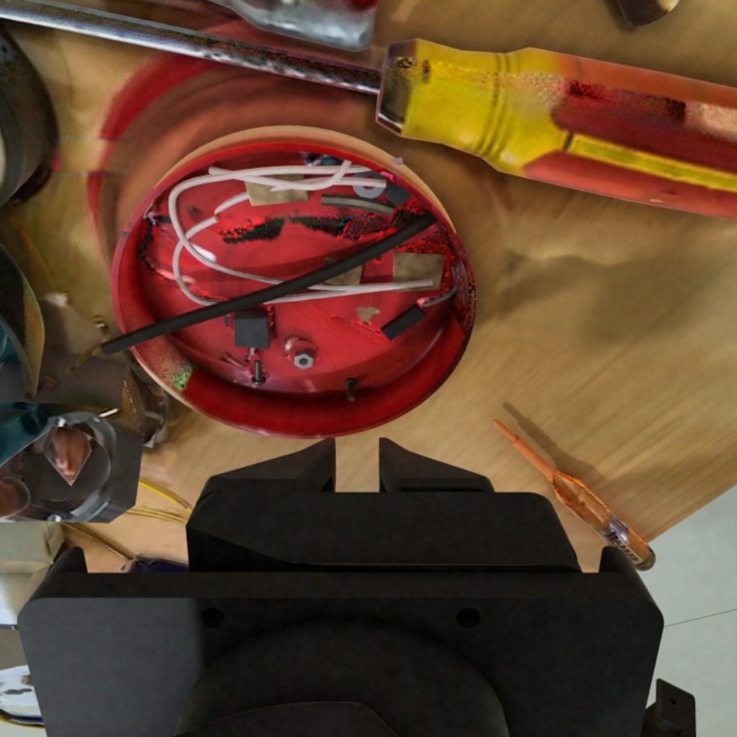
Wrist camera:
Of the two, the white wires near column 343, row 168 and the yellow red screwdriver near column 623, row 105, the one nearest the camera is the yellow red screwdriver.
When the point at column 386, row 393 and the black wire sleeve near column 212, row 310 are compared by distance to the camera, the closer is the black wire sleeve near column 212, row 310.
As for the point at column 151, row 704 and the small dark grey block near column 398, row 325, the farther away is the small dark grey block near column 398, row 325.
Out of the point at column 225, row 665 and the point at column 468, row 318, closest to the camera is the point at column 225, row 665.
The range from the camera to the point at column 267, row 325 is 8.2 inches.
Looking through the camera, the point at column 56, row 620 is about 3.8 inches away.
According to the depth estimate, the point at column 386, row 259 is 7.8 inches from the camera.
